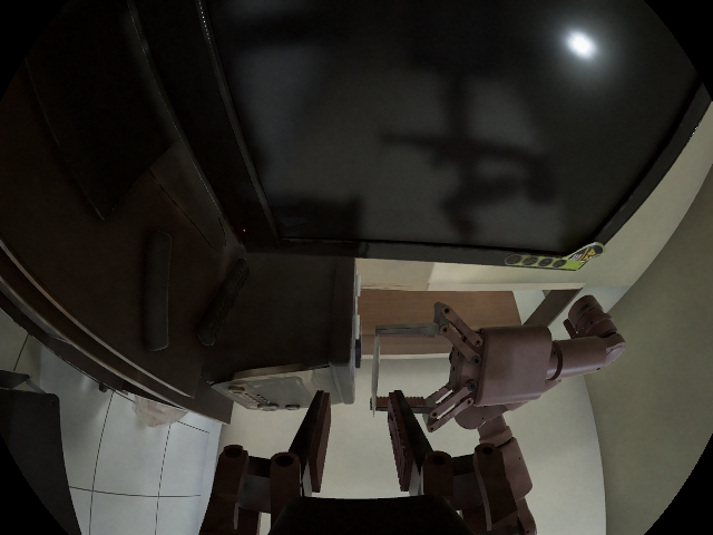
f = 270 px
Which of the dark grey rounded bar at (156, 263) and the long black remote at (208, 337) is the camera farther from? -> the long black remote
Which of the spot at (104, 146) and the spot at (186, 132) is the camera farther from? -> the spot at (186, 132)
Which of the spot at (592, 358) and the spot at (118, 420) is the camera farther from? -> the spot at (118, 420)
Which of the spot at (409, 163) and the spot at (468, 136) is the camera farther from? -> the spot at (409, 163)
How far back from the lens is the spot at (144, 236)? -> 241 mm
